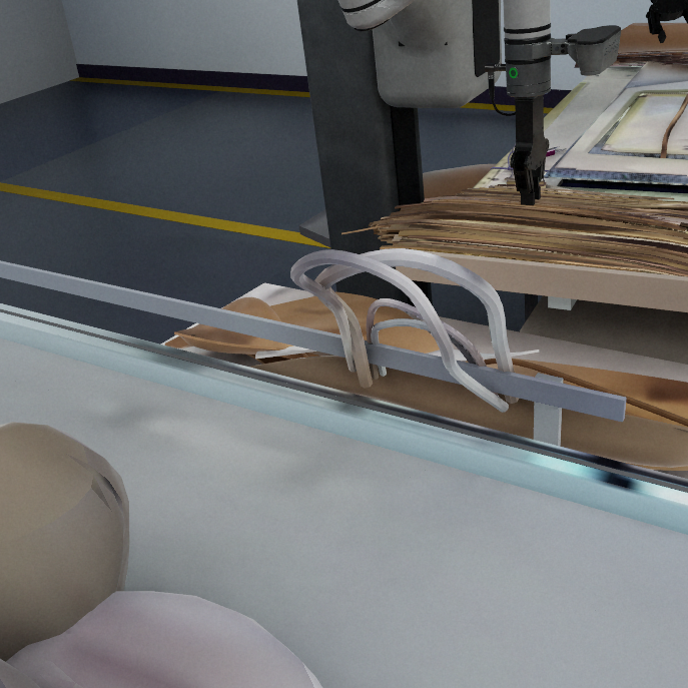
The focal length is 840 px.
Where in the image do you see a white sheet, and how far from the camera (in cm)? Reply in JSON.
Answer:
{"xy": [648, 129], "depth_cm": 149.0}

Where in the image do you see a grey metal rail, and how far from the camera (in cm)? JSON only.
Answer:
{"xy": [100, 288], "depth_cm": 101.2}

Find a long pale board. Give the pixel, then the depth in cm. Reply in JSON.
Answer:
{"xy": [499, 269], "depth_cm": 109.4}

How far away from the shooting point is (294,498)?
77.7cm

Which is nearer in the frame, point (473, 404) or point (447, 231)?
point (473, 404)

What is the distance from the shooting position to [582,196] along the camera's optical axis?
4.185ft

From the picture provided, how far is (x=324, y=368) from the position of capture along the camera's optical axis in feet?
3.016

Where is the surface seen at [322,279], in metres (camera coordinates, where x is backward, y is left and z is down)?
(-0.695, 0.017, -0.053)

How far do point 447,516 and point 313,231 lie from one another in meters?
1.971

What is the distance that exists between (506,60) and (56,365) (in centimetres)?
67.9

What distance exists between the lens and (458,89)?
1.464 metres

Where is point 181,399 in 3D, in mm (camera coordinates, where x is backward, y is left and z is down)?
(-940, 181, 62)

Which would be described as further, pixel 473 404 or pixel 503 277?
pixel 503 277

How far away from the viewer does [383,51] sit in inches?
58.73

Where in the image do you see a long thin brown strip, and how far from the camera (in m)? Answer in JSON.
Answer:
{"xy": [451, 225], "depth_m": 1.216}

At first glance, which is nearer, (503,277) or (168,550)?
(168,550)

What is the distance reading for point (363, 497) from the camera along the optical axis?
30.28 inches

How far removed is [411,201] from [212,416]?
3.132 ft

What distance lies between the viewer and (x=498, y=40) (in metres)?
1.538

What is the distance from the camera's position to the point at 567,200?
4.165 feet

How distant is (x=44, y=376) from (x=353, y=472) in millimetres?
433
